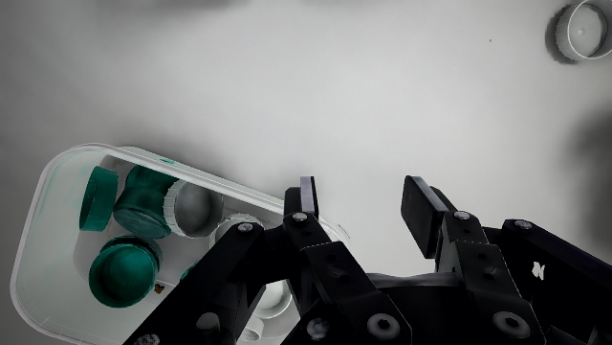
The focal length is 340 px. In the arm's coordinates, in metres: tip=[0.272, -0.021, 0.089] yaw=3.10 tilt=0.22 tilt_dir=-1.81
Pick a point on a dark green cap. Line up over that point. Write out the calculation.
Dark green cap: at (148, 205)
Going straight down, the gripper lands at: (333, 168)
Offset right in the image ≈ -0.117 m
Offset up in the image ≈ -0.015 m
Image right, in the arm's axes = (cos(yaw), sin(yaw)) = (cos(3.10), sin(3.10)) = (-0.999, 0.042)
Image up, in the arm's axes = (-sin(yaw), cos(yaw)) = (-0.042, -0.999)
Move = offset right · image right + offset up · image up = -0.117 · (-0.999, 0.042) + (-0.015) · (-0.042, -0.999) = (0.118, 0.010) m
Goal = tip + move = (0.272, -0.021) + (0.118, 0.010) = (0.390, -0.011) m
Length of the move = √(0.118² + 0.010²) = 0.118 m
Lined up before moving (within 0.02 m)? 0.118 ≥ 0.02, so no
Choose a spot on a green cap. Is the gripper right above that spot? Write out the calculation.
Green cap: at (127, 273)
Going straight down, the gripper lands at: (333, 168)
Offset right in the image ≈ -0.143 m
Offset up in the image ≈ -0.068 m
Image right, in the arm's axes = (cos(yaw), sin(yaw)) = (cos(3.10), sin(3.10)) = (-0.999, 0.042)
Image up, in the arm's axes = (-sin(yaw), cos(yaw)) = (-0.042, -0.999)
Move = offset right · image right + offset up · image up = -0.143 · (-0.999, 0.042) + (-0.068) · (-0.042, -0.999) = (0.146, 0.062) m
Goal = tip + move = (0.272, -0.021) + (0.146, 0.062) = (0.418, 0.041) m
Length of the move = √(0.146² + 0.062²) = 0.159 m
Lined up (within 0.02 m)? 0.159 ≥ 0.02, so no
